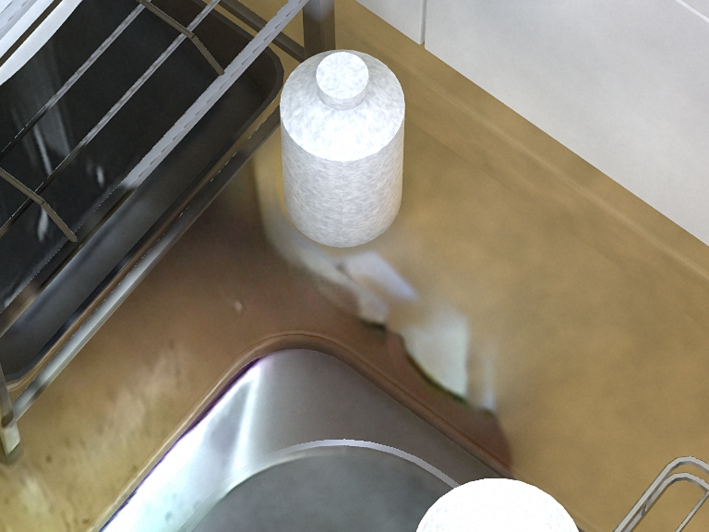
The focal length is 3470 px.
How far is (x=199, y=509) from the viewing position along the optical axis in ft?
5.462

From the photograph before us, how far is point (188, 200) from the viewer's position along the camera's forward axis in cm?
169.4

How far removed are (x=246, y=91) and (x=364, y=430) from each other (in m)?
0.180

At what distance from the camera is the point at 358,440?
1679mm

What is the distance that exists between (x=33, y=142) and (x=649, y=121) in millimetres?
321

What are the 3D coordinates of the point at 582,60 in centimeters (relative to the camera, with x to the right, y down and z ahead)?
(10.3, -9.3, 157.0)

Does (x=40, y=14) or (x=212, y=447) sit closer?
(x=40, y=14)

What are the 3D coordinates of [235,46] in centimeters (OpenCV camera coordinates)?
(-5.8, -10.8, 171.2)

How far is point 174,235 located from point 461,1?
17.9cm

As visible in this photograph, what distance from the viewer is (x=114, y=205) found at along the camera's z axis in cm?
156.8

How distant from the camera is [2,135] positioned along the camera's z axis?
67.33 inches

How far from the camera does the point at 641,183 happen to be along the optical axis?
163.1 cm

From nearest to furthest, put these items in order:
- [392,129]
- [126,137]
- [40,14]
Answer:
[40,14]
[392,129]
[126,137]

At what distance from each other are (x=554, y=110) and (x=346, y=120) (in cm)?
10.6

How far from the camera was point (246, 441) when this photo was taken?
1.677 m

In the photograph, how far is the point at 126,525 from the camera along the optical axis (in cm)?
166.1

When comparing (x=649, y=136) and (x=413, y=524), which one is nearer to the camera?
(x=649, y=136)
